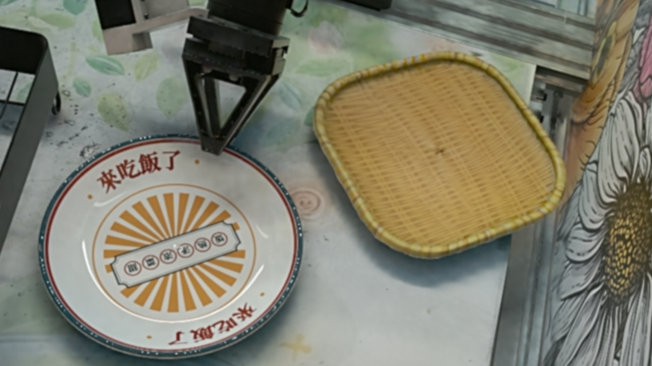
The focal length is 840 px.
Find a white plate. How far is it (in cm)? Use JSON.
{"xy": [127, 213], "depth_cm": 67.4}
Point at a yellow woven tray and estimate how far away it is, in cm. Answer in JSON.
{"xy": [478, 152], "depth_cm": 75.6}
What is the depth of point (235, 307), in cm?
64.7
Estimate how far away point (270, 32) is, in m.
0.66
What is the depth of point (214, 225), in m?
0.68
